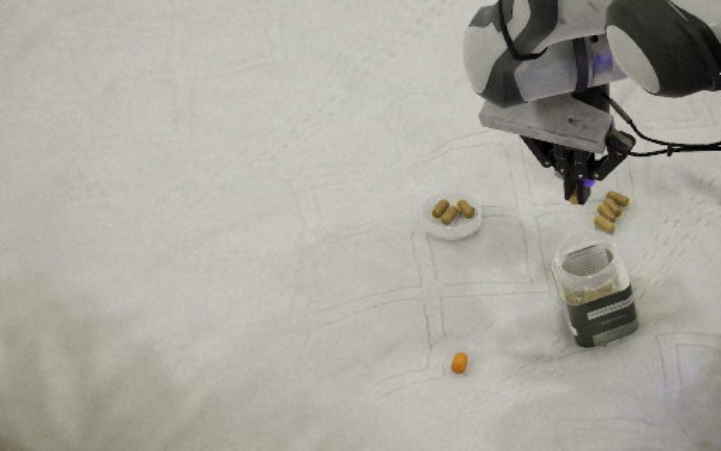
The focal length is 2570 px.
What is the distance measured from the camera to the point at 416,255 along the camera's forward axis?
108.02 inches

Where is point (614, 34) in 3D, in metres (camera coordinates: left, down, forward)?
(-0.206, -0.155, 2.082)

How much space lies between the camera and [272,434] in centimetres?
266.9

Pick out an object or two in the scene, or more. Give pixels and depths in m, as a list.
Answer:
- white jar lid (459, 227): 2.752 m
- clear jar (610, 306): 2.613 m

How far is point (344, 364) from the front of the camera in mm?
2675

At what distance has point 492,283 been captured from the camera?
2.715 m

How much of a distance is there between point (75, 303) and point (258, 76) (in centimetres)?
40.1

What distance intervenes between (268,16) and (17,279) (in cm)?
49.2

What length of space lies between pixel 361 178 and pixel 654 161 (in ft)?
1.068

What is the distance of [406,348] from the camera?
265.3cm

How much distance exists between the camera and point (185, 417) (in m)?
2.693

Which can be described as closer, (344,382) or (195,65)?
(344,382)

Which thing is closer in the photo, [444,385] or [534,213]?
[444,385]

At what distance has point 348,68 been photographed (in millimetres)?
3013

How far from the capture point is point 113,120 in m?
2.965

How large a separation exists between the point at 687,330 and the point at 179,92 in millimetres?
712

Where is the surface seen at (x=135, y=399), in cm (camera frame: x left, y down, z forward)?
(23.8, 18.5, 272.6)

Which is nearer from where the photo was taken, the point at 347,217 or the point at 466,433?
the point at 466,433
